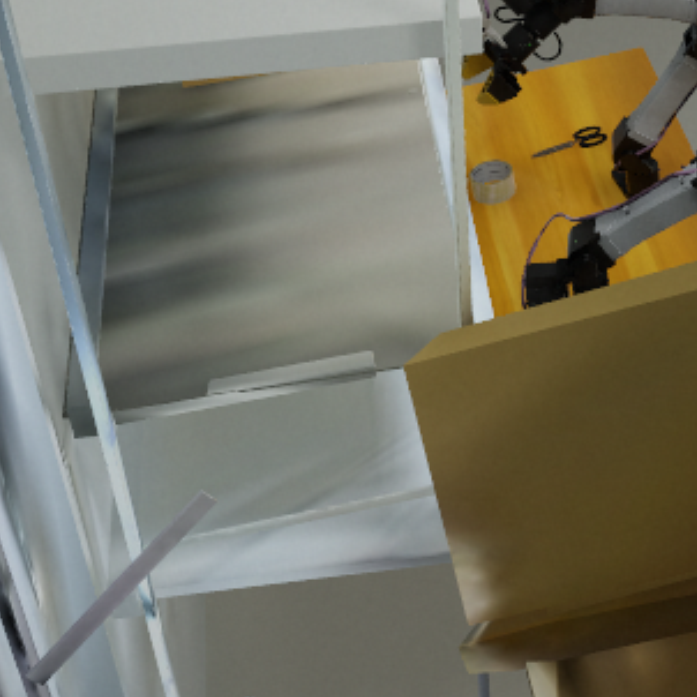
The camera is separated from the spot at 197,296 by 2.19 m.
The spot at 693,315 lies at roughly 1.88 m from the camera.
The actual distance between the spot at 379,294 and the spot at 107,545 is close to 0.53 m.
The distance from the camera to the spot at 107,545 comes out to 2.26 m.
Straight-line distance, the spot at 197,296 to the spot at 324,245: 0.19 m.
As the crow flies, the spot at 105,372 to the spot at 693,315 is 0.76 m.
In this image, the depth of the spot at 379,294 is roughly 2.13 m.
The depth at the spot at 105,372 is 2.09 m.
